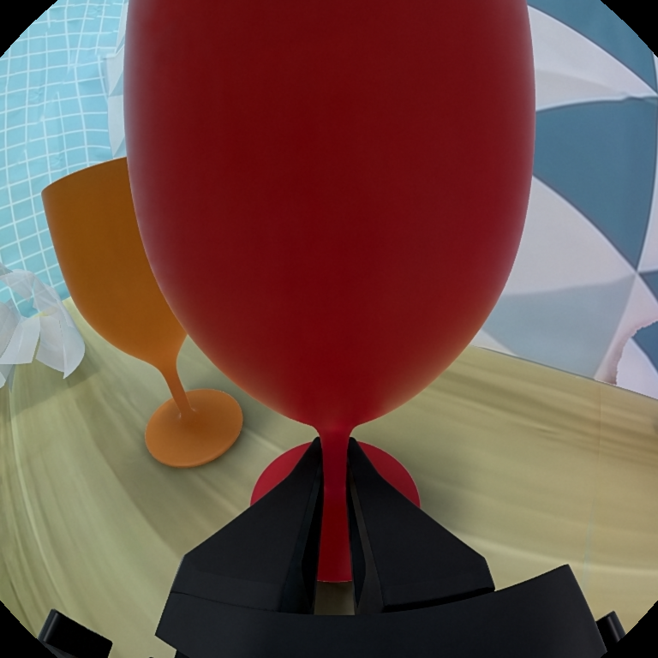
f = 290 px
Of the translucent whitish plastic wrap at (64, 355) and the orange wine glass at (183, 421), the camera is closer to the orange wine glass.
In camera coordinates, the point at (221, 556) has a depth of 1.5 inches.
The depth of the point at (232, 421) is 7.3 inches.
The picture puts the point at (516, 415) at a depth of 7.1 inches.
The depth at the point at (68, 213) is 2.9 inches.
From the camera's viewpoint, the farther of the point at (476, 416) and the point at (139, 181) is the point at (476, 416).
